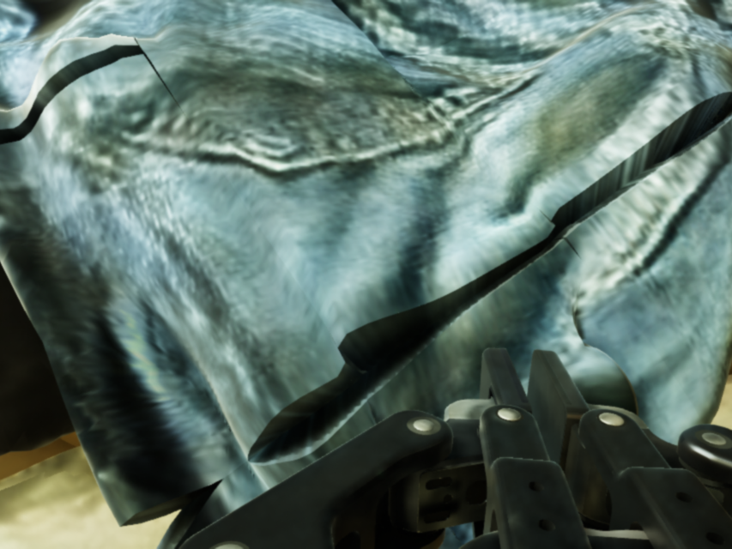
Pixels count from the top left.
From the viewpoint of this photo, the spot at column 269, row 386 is 15.8 centimeters away.
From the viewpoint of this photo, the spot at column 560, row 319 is 17.2 centimeters away.
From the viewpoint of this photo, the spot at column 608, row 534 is 9.0 centimeters away.
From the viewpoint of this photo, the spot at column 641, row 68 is 20.9 centimeters away.
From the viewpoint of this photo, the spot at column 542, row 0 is 28.0 centimeters away.
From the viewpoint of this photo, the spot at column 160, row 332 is 20.3 centimeters away.
